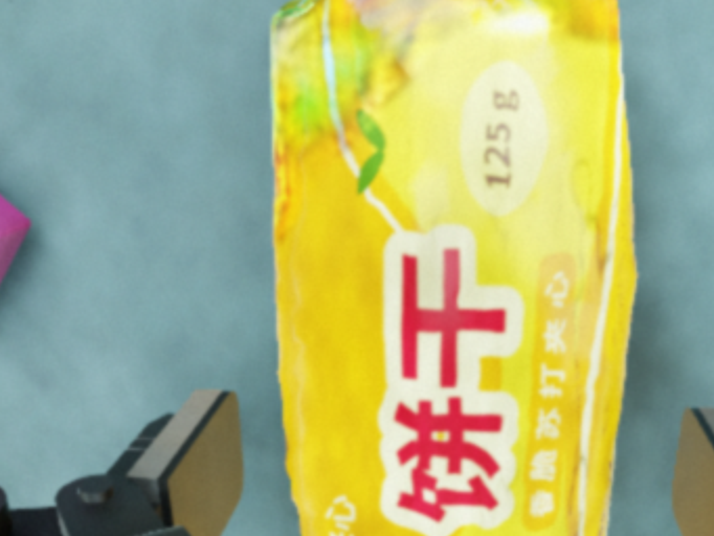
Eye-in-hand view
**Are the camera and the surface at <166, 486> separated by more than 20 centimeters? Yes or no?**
No.

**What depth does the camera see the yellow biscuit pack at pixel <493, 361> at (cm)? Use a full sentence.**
Relative to the camera, the yellow biscuit pack at pixel <493, 361> sits at a depth of 12 centimeters.

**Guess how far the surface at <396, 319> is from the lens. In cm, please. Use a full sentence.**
The camera is separated from the surface at <396, 319> by 12 centimeters.

